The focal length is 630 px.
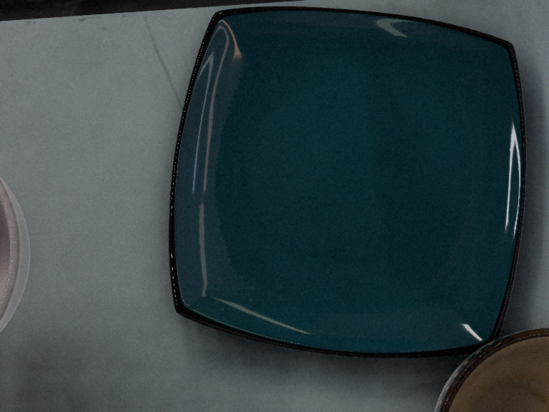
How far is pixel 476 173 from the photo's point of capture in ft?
1.142

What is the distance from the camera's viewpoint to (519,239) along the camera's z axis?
33.3 centimetres

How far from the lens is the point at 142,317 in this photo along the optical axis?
1.147ft

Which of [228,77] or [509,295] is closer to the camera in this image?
[509,295]

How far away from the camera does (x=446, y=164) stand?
0.352m

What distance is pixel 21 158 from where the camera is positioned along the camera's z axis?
1.189 feet

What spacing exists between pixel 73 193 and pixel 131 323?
0.081 meters

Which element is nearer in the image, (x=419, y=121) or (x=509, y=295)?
(x=509, y=295)

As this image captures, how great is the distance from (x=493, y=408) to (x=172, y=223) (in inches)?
7.69

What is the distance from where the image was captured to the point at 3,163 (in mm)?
362

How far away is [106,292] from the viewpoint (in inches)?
13.84

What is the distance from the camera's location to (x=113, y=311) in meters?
0.350

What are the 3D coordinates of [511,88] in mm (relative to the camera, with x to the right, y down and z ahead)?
(128, -64, 342)

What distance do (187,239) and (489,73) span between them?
18.8 cm

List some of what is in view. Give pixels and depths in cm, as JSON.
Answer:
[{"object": "teal square plate", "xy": [278, 194], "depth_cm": 35.1}]

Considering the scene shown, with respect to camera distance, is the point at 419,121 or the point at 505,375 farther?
the point at 419,121

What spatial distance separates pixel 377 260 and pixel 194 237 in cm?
10.0

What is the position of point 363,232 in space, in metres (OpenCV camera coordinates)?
(0.049, 0.014, 0.348)
